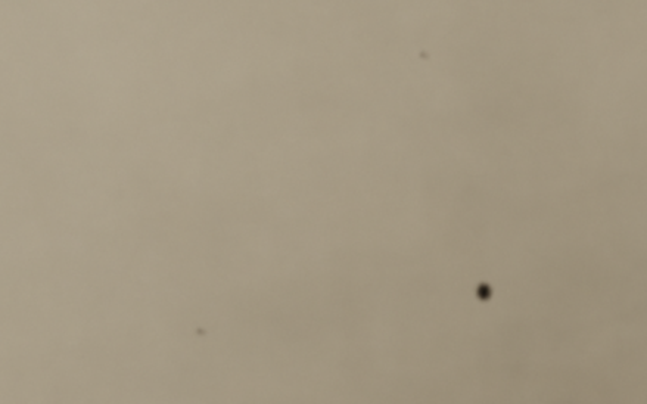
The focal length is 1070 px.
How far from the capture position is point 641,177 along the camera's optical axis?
0.16 metres

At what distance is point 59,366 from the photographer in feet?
0.54

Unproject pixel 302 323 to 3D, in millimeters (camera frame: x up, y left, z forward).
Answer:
(-19, 3, 164)

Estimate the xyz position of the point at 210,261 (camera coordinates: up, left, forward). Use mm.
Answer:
(-9, 17, 163)

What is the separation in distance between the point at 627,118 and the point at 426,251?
0.121 feet

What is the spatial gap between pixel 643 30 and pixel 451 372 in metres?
0.06

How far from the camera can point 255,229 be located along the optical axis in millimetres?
163

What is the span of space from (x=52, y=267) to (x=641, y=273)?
0.09 metres

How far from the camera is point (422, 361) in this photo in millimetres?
165

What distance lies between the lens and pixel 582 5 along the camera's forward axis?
0.532 ft

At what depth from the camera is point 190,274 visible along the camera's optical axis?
0.534 feet

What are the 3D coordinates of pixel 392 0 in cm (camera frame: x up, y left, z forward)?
(3.0, -1.0, 16.1)

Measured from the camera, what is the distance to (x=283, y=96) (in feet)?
0.53

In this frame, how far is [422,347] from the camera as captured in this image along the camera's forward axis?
0.17 metres

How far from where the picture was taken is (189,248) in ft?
0.53
